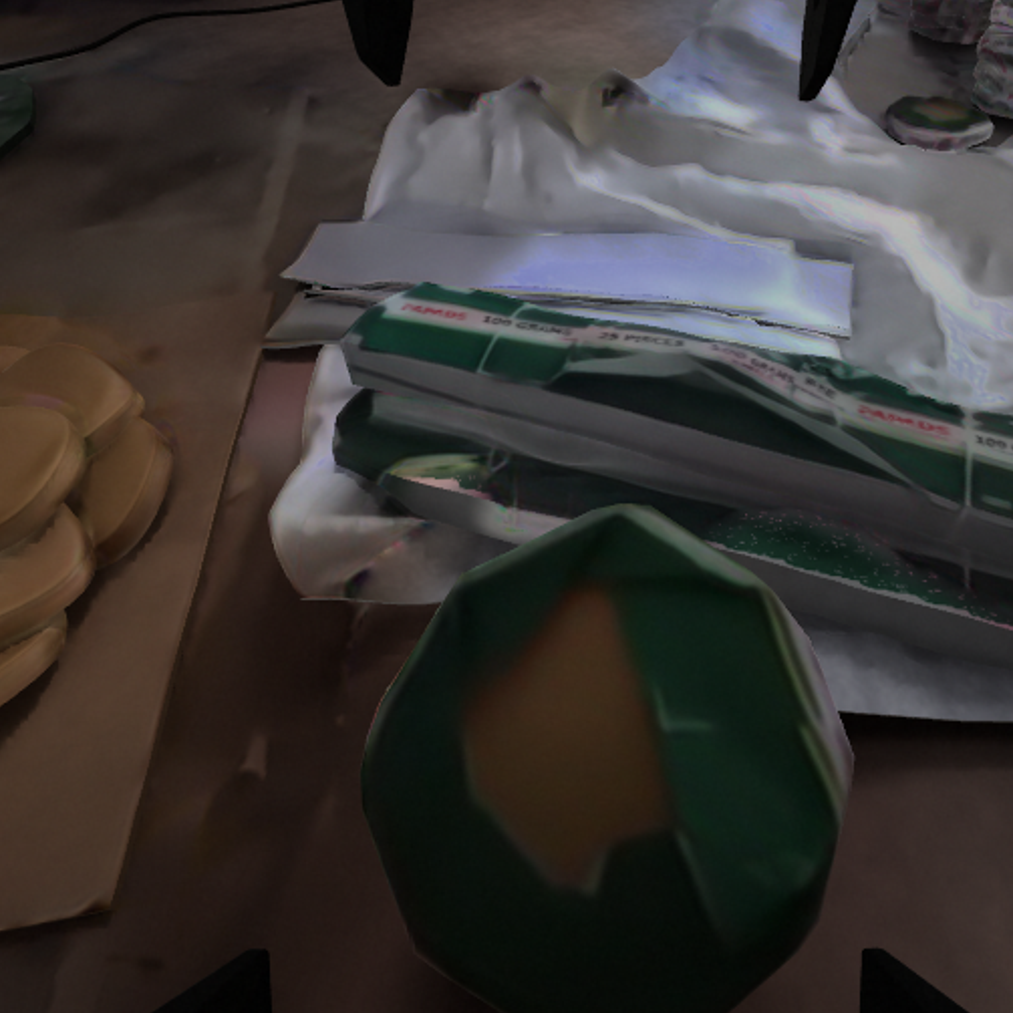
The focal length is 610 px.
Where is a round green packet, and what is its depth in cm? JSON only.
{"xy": [691, 756], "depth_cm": 12.0}
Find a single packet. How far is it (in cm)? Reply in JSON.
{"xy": [945, 113], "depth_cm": 56.8}
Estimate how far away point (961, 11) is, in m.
0.677
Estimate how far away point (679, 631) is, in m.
0.135
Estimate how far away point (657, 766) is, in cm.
11.9
